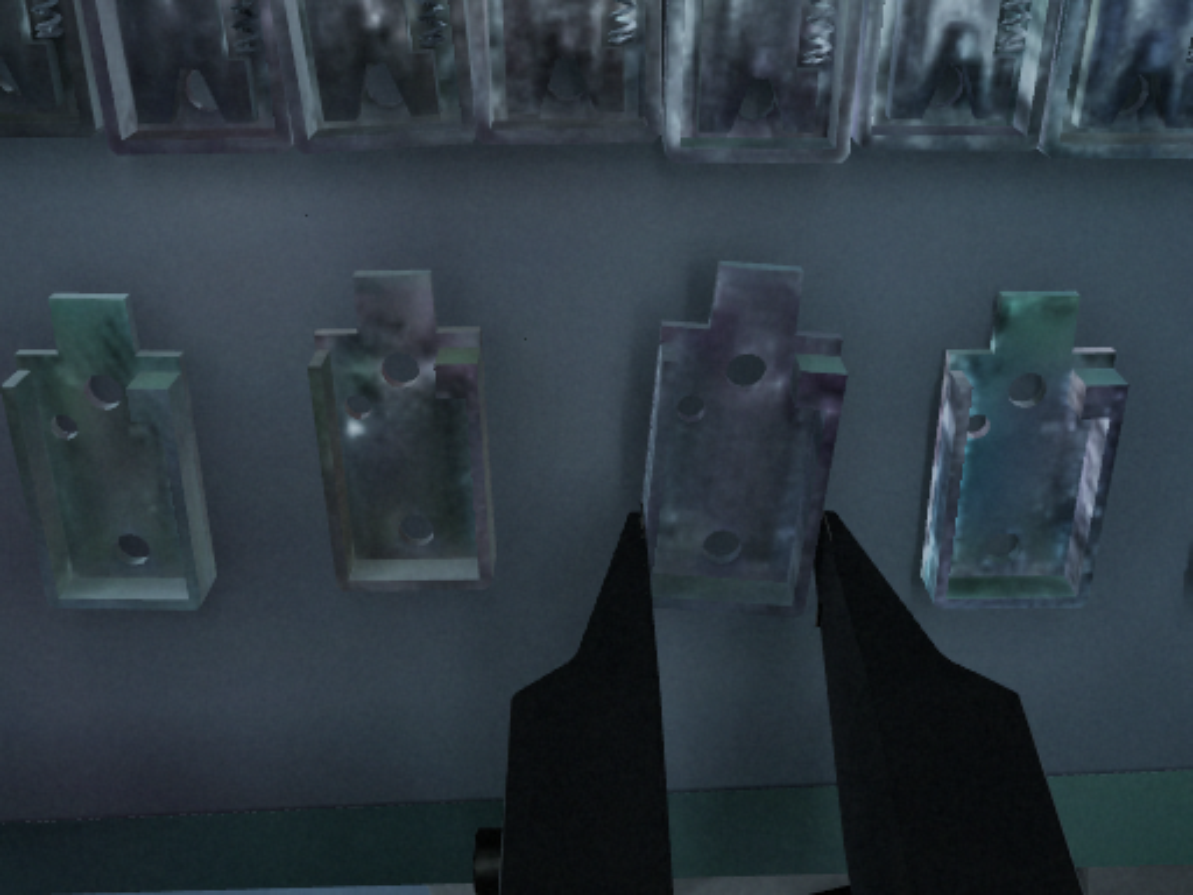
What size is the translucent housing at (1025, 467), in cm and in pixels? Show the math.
Real size ≈ 3.8 cm
Edges: (1009, 607), (1046, 291)
Size in pixels = √((1046 - 1009)² + (607 - 291)²) = 318 px
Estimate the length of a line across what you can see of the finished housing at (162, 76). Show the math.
Real size ≈ 1.8 cm
Edges: (96, 78), (281, 75)
Size in pixels = √((281 - 96)² + (78 - 75)²) = 185 px
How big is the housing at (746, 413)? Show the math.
Real size ≈ 3.8 cm
Edges: (725, 612), (763, 263)
Size in pixels = √((763 - 725)² + (612 - 263)²) = 351 px
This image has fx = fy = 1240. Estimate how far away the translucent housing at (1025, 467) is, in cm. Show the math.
Distance from the camera = focal length · real size / size in pixels = 1240 · 3.8 / 318 = 14.8 cm
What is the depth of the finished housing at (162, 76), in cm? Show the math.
Distance from the camera = focal length · real size / size in pixels = 1240 · 1.8 / 185 = 12.1 cm
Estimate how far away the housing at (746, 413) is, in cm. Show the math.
Distance from the camera = focal length · real size / size in pixels = 1240 · 3.8 / 351 = 13.4 cm
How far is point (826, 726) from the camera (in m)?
0.167
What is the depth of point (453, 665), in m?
0.163
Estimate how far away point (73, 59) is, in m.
0.121
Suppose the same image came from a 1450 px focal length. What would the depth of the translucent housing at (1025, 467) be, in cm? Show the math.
Distance from the camera = focal length · real size / size in pixels = 1450 · 3.8 / 318 = 17.3 cm
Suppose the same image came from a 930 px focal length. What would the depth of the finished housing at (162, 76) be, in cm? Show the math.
Distance from the camera = focal length · real size / size in pixels = 930 · 1.8 / 185 = 9.0 cm
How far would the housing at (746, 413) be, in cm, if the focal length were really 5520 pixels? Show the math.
Distance from the camera = focal length · real size / size in pixels = 5520 · 3.8 / 351 = 59.8 cm
